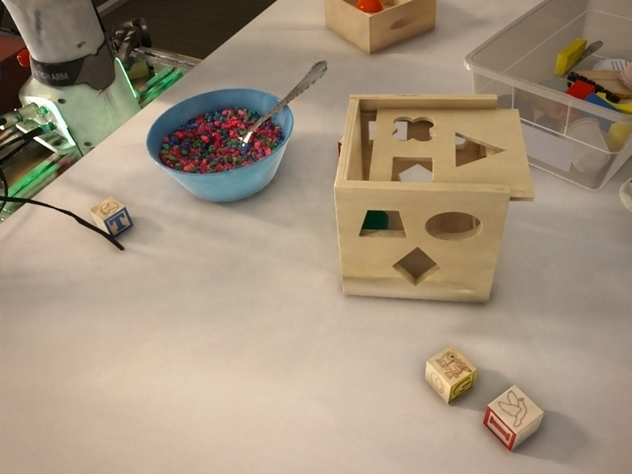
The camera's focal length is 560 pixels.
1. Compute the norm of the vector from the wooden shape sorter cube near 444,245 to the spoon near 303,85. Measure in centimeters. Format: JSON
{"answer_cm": 30.5}
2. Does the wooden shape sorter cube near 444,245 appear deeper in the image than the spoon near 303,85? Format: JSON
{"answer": false}
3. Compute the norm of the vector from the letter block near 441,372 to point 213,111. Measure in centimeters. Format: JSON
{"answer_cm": 45.7}
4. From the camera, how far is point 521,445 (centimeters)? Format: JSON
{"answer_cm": 44.4}
